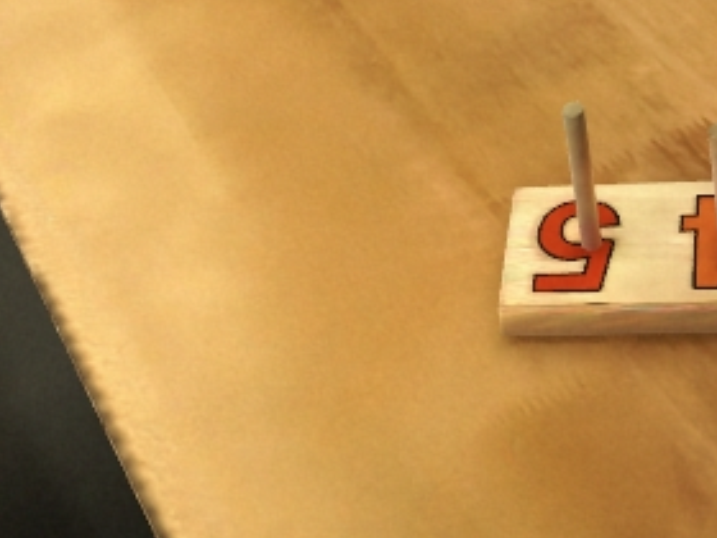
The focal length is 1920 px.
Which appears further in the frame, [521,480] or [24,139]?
[24,139]

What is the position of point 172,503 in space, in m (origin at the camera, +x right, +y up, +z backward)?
(-0.053, -0.067, -0.550)

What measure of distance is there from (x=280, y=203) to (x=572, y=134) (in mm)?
127

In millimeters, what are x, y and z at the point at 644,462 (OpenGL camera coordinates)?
(79, -53, -530)

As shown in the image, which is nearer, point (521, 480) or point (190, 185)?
point (521, 480)

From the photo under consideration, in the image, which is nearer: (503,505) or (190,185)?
(503,505)

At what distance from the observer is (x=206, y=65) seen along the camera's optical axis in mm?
705

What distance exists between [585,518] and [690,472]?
0.105 ft

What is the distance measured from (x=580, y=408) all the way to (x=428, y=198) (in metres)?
0.11

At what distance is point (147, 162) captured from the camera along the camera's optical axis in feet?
2.19

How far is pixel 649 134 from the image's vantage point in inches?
24.87

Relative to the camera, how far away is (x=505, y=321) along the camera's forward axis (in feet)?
1.87

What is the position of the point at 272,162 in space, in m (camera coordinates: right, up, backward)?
(-0.029, 0.036, -0.656)

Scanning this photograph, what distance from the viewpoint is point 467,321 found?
0.58 m

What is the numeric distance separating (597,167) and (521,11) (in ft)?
0.31

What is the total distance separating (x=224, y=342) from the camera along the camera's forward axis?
59.5 cm

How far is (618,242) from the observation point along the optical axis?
579 millimetres

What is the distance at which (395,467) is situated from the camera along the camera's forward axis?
545mm

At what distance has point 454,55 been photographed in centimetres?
68.2

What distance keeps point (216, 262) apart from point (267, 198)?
0.108ft

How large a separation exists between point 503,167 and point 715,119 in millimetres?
71
